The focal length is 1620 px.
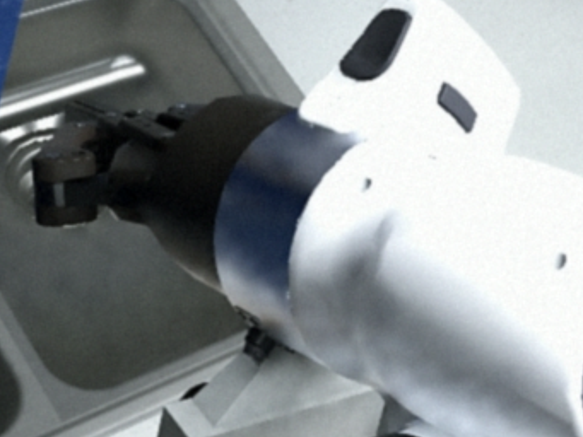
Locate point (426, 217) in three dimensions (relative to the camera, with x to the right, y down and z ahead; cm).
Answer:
(4.0, 0.0, 47.6)

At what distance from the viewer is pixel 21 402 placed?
142.9 cm

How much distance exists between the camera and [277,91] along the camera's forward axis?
5.590 feet

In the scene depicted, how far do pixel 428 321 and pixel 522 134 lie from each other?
1.339 meters

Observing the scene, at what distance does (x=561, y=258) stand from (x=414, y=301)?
0.159 feet

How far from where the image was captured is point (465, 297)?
453 millimetres

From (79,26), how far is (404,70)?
1234 mm

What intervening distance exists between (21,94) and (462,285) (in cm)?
135.1

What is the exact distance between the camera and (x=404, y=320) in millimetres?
471

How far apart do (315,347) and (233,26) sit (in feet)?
4.069

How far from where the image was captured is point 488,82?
57.7cm

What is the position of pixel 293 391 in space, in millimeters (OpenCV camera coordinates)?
(1, 63, 588)

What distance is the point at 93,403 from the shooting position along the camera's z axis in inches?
56.96

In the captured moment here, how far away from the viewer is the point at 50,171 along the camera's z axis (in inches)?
24.26

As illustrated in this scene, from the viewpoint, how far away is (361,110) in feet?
1.754

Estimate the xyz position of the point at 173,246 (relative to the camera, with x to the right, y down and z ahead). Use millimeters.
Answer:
(-43, 10, 598)

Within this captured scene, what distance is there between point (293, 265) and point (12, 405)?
3.222 ft

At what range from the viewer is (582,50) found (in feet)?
6.174
